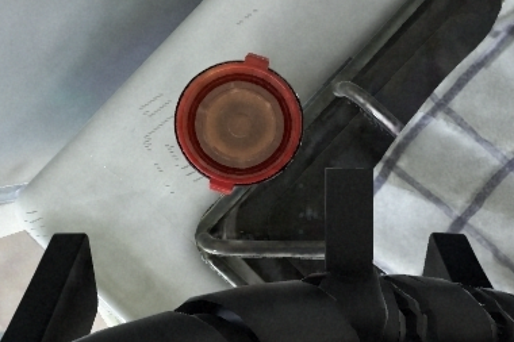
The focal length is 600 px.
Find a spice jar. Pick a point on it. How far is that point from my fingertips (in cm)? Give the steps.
Where the fingertips would meet: pixel (259, 241), depth ~ 13.8 cm
Spice jar: pixel (225, 138), depth ~ 20.3 cm
Ahead = object depth - fingertip depth = 20.3 - 13.8 = 6.5 cm
Right of the fingertips ~ -1.2 cm
Down from the fingertips ~ -2.4 cm
Straight-line distance = sqrt(ahead**2 + right**2 + down**2) = sqrt(6.5**2 + (-1.2)**2 + (-2.4)**2) = 7.0 cm
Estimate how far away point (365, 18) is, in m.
0.30
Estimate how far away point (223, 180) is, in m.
0.18
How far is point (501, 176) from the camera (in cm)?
25.9
